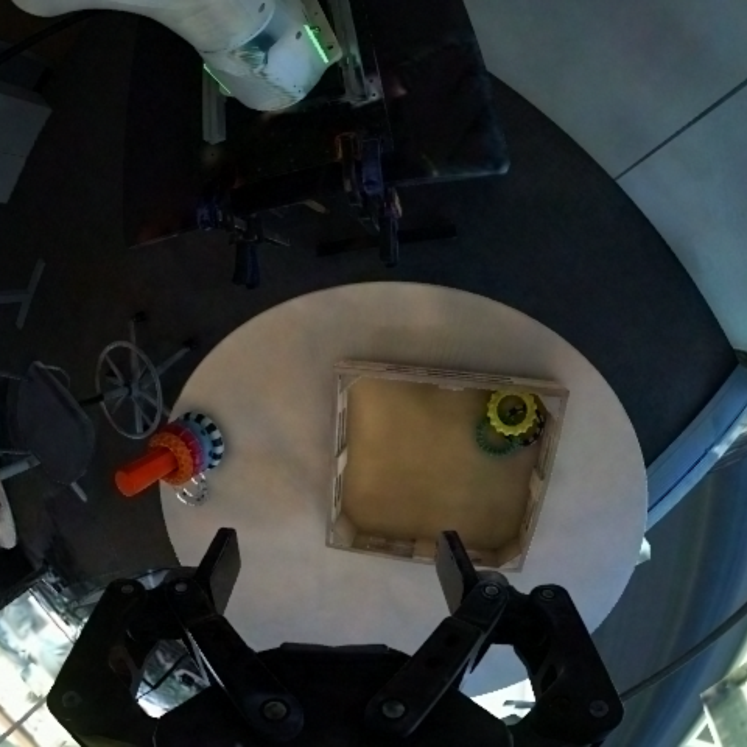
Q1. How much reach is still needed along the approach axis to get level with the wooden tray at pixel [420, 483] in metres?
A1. around 0.353 metres

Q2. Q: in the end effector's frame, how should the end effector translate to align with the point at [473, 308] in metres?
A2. 0.174 metres to the right, 0.096 metres up

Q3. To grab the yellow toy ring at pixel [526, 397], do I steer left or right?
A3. right

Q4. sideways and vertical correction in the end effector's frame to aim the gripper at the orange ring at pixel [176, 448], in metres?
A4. 0.246 metres to the left, 0.106 metres down

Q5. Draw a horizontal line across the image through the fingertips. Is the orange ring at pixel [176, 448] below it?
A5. nope

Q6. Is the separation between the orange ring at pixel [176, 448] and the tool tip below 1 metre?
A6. yep

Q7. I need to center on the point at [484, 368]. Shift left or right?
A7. right

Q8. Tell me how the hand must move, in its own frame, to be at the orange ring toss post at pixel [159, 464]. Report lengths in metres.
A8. 0.265 metres to the left, 0.121 metres down, 0.321 metres forward

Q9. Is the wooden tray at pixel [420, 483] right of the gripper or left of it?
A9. right

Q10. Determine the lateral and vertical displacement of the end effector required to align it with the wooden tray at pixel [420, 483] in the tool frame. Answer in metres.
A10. 0.116 metres to the right, 0.156 metres down

